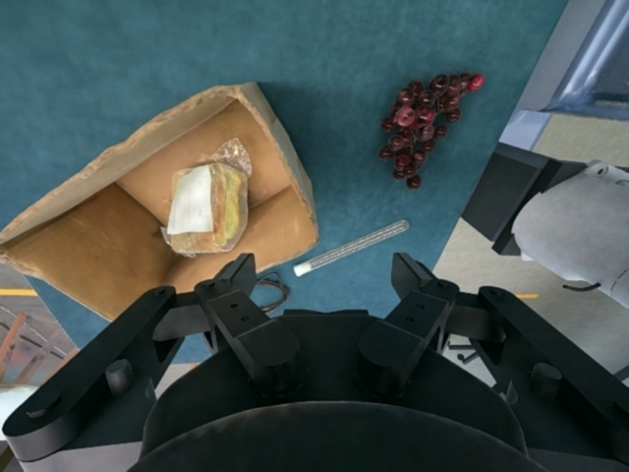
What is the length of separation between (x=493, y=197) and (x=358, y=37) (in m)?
0.371

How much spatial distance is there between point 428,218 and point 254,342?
0.402 m

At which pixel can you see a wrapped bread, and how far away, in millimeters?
(204, 214), 259 millimeters

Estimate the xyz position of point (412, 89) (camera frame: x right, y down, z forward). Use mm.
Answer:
(114, -170, 275)

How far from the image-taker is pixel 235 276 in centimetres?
11.3

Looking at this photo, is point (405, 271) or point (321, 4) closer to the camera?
point (405, 271)

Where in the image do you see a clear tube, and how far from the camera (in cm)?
(387, 231), 38.4 cm

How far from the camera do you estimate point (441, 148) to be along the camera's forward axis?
33.4 centimetres

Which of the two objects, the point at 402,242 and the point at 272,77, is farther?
the point at 402,242

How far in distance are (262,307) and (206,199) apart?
11.36 inches

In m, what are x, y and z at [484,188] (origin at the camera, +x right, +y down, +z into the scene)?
(0.333, -0.094, 0.465)

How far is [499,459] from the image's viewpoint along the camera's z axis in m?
0.023

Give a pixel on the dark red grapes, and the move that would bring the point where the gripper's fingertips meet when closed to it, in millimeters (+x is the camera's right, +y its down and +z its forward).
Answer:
[405,136], offset (107, -141, 139)

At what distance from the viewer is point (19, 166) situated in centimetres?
29.3

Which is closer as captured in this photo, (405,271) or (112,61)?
(405,271)

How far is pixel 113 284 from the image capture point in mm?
254

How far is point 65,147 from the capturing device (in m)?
0.286

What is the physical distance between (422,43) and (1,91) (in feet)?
1.501

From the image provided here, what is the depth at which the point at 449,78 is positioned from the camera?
27.7 centimetres

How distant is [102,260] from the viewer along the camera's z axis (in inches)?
9.98
